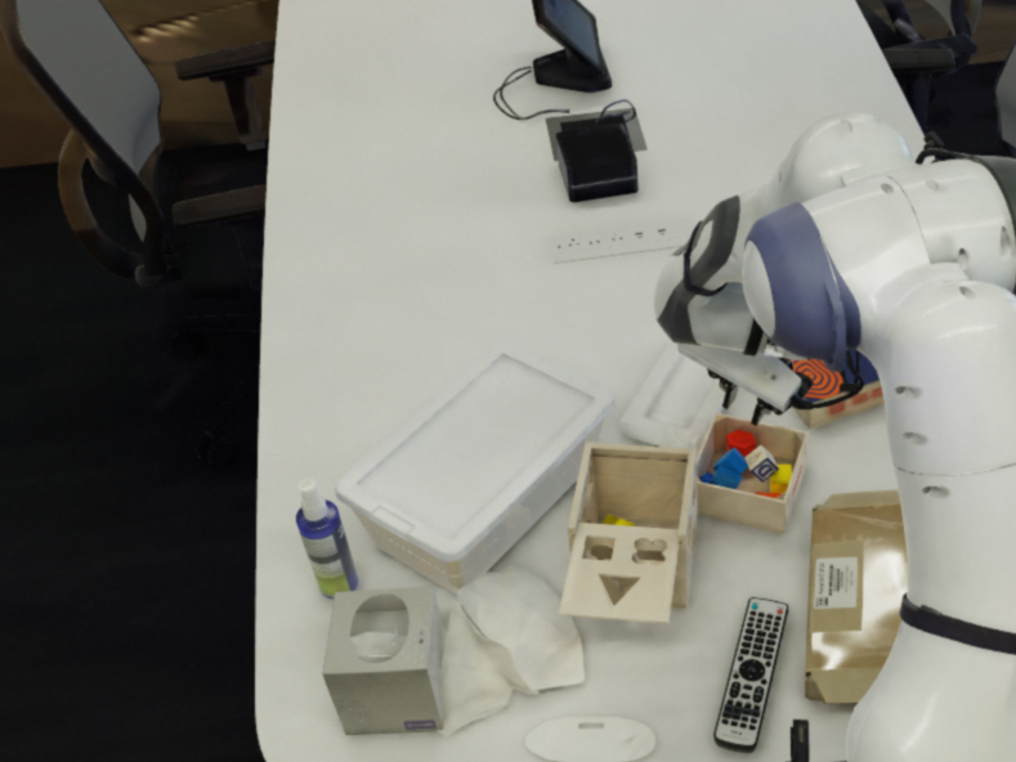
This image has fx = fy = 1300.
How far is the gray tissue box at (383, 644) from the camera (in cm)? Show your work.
Real size ≈ 16.7 cm
Edges: (381, 589), (387, 733)
Size in pixels = √((387 - 381)² + (733 - 589)²) = 144 px
Distance = focal length · real size / size in pixels = 1300 · 16.7 / 144 = 150.8 cm
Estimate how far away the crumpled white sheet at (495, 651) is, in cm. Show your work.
Real size ≈ 13.6 cm
Edges: (468, 583), (511, 691)
Size in pixels = √((511 - 468)² + (691 - 583)²) = 116 px
Distance = focal length · real size / size in pixels = 1300 · 13.6 / 116 = 152.4 cm
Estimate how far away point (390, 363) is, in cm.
193.6
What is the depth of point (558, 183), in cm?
225.2
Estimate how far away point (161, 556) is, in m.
2.648
